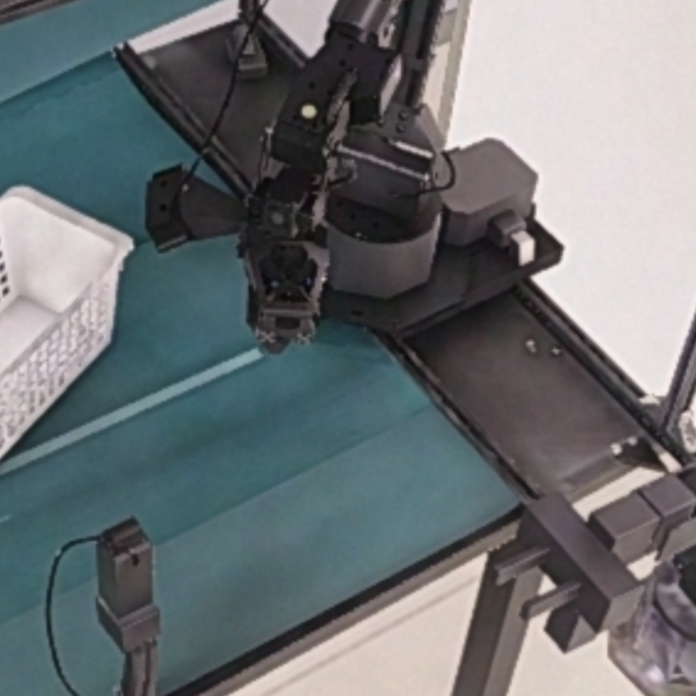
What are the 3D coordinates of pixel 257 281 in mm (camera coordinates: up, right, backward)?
(53, -73, -1396)

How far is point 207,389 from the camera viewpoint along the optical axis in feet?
5.478

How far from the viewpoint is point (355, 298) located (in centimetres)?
171.3

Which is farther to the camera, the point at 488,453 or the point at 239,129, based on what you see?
the point at 239,129

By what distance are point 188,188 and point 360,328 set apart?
1.280 ft

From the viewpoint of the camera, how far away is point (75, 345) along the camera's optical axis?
1.688 metres

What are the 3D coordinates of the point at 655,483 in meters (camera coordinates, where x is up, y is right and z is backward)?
(-0.100, 0.227, -1.272)

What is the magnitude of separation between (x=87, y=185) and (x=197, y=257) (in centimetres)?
15.8

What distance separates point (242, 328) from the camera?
1728 millimetres

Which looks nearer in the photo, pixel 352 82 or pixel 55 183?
pixel 352 82

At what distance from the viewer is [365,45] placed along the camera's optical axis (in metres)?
1.374

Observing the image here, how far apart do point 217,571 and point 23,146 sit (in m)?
0.597

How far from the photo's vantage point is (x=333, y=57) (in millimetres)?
1368

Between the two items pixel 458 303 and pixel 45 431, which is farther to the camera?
pixel 458 303

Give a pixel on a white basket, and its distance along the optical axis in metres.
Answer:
(79,257), 1.651 metres

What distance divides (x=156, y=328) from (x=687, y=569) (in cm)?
59.0

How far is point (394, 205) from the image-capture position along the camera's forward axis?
5.528ft

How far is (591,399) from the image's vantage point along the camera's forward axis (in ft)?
5.622
